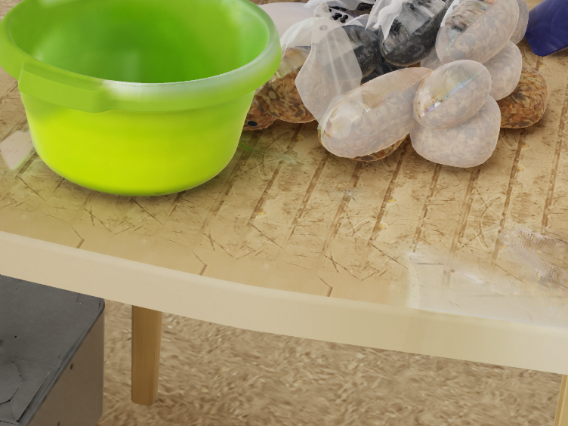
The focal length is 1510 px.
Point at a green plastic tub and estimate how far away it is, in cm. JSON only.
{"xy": [97, 111], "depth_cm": 129.6}
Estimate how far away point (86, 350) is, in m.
2.069
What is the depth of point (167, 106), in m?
1.313
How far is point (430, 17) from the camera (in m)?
1.519
